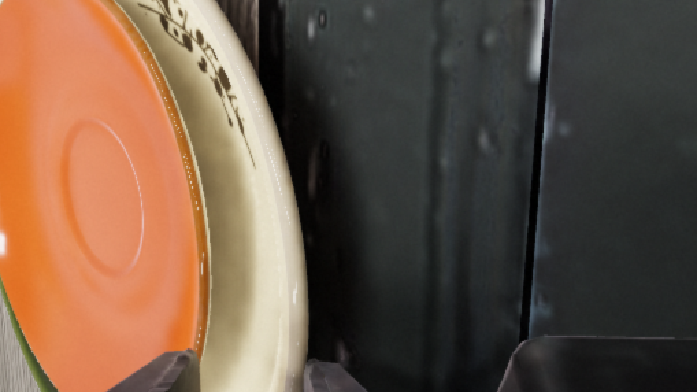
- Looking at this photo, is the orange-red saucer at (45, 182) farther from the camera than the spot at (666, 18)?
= Yep
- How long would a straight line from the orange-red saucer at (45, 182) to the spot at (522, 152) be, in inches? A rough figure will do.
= 6
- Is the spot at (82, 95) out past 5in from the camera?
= Yep
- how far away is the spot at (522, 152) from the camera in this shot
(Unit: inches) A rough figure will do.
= 5
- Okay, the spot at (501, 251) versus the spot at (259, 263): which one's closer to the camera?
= spot at (501, 251)
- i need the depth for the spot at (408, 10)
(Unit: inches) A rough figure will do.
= 5
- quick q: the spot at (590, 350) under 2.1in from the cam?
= Yep
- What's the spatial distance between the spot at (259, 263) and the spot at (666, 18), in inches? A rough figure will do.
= 4
